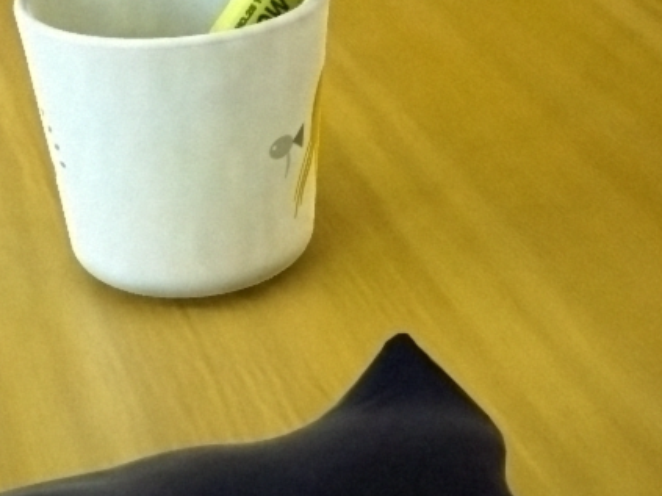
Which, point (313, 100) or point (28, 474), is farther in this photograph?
point (313, 100)

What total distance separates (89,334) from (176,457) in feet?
0.58

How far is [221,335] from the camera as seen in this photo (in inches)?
22.17

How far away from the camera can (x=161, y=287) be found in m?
0.57

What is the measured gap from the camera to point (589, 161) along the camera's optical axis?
0.66 metres

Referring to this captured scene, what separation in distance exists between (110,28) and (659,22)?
270 millimetres

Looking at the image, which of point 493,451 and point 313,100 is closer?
point 493,451

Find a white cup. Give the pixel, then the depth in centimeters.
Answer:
(223,138), 55.0 centimeters

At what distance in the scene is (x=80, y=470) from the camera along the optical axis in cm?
50.1

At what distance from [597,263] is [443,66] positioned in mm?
178

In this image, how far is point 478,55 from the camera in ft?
2.49

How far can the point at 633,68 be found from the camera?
0.74 meters

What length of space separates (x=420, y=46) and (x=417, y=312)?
226mm

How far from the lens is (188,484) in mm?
373

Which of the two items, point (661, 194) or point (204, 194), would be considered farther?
point (661, 194)

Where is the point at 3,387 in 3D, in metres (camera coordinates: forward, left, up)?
(0.541, 0.093, -0.040)

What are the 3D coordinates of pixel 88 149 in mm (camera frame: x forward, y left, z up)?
(557, 71, 29)

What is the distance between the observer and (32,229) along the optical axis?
634 mm
